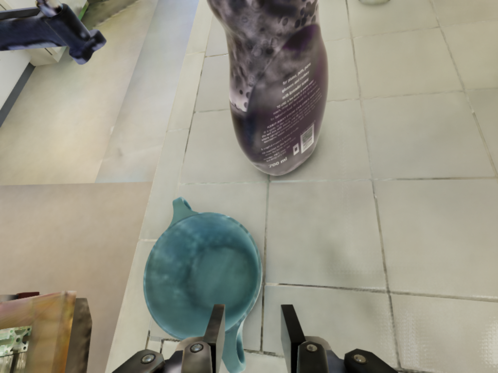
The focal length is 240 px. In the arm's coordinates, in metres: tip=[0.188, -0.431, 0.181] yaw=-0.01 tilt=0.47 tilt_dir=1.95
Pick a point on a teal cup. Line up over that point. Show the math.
Teal cup: at (205, 259)
Spot straight below the gripper: (268, 311)
Error right in the picture ≈ -0.065 m
Error up in the picture ≈ 0.050 m
Picture right, in the arm's axes = (cos(yaw), sin(yaw)) = (cos(-0.01), sin(-0.01)) = (1.000, -0.010)
Picture up, in the arm's axes = (-sin(yaw), cos(yaw)) = (0.010, 1.000)
Move = error right * picture right + error up * picture up = -0.065 * (1.000, -0.010) + 0.050 * (0.010, 1.000) = (-0.065, 0.051) m
Target = tip + move = (0.188, -0.431) + (-0.065, 0.051) = (0.123, -0.380) m
Length of the move = sqrt((-0.065)^2 + 0.051^2) = 0.083 m
Lined up to begin with (within 0.02 m)? 0.083 >= 0.02, so no
